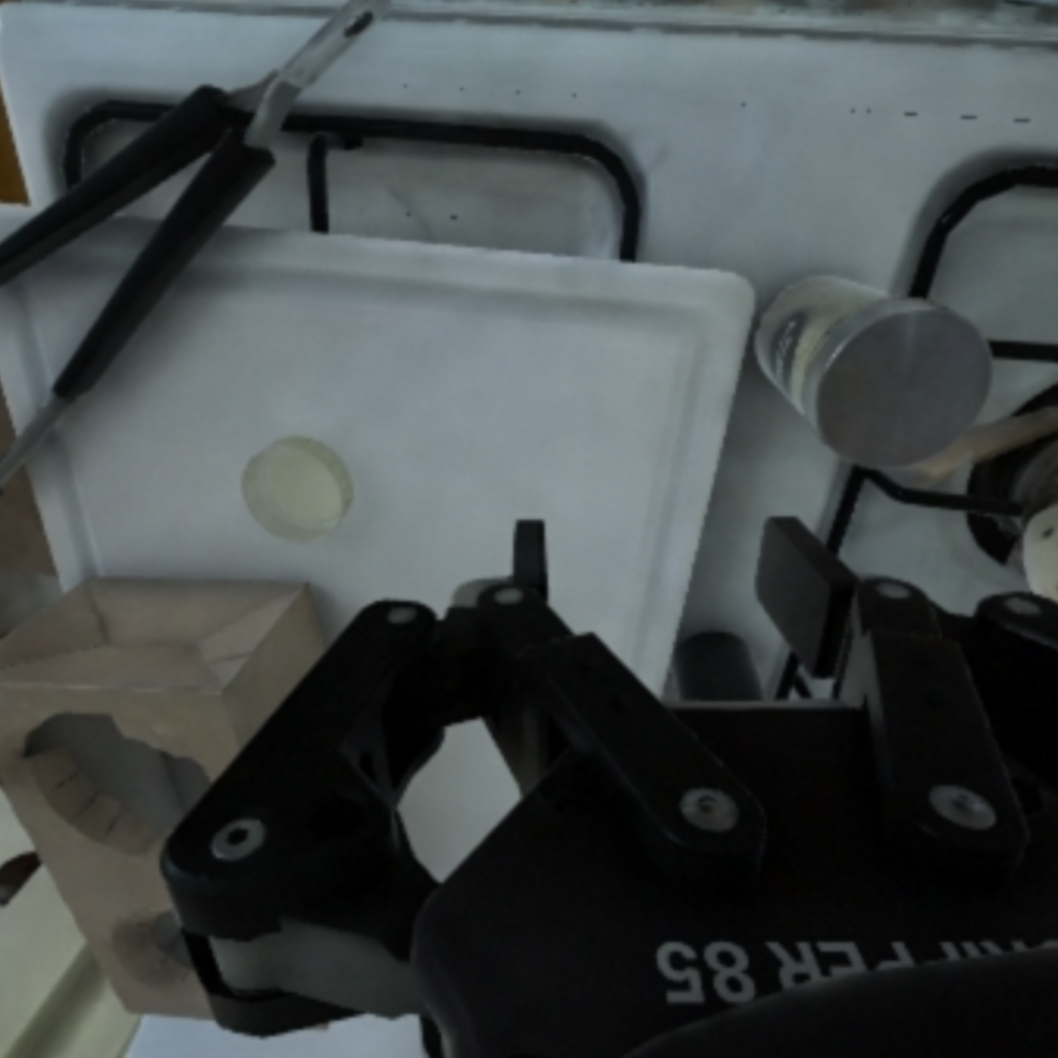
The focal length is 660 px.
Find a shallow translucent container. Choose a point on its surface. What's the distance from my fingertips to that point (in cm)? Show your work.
Where the fingertips would meet: at (650, 547), depth ≈ 16.6 cm
Shallow translucent container: at (308, 489), depth ≈ 27.3 cm
Ahead = object depth - fingertip depth = 27.3 - 16.6 = 10.7 cm
Right of the fingertips ≈ -11.8 cm
Down from the fingertips ≈ -2.6 cm
Straight-line distance = sqrt(ahead^2 + right^2 + down^2) = sqrt(10.7^2 + (-11.8)^2 + (-2.6)^2) = 16.1 cm
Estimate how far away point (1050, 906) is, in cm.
6.4
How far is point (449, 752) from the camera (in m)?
0.335
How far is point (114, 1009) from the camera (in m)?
0.501
